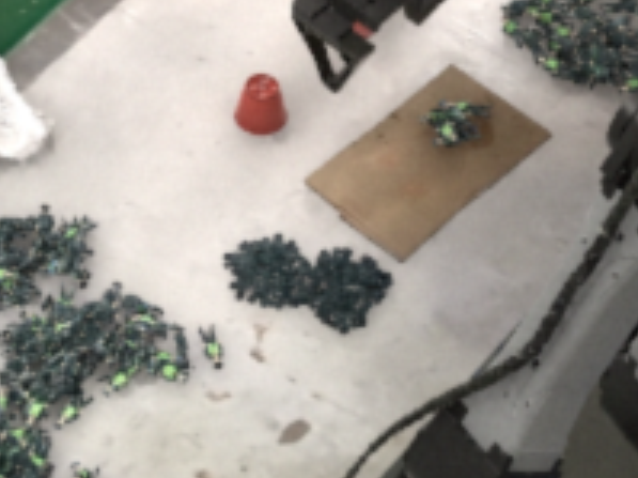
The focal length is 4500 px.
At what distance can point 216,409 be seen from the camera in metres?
3.060

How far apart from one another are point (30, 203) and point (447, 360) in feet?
1.057

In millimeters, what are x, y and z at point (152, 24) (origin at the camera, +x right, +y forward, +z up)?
(-122, 3298, 157)

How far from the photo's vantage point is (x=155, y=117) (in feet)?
10.621

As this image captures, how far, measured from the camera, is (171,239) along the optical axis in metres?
3.161

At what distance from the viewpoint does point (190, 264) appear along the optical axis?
3.145 metres

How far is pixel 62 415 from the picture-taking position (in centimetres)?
304.5

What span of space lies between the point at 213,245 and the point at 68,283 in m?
0.107

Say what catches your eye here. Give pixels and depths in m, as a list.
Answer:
- upturned red cup (261, 117): 3.218 m
- brown board (395, 194): 3.191 m

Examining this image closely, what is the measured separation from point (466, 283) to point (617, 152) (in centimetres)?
38.8

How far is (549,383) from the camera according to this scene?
2813 millimetres

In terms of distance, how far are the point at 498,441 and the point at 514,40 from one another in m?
0.535

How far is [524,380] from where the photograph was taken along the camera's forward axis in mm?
2820

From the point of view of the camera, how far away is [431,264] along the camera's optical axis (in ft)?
10.344

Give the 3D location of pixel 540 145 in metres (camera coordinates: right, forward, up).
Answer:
(0.159, 3.230, 0.067)
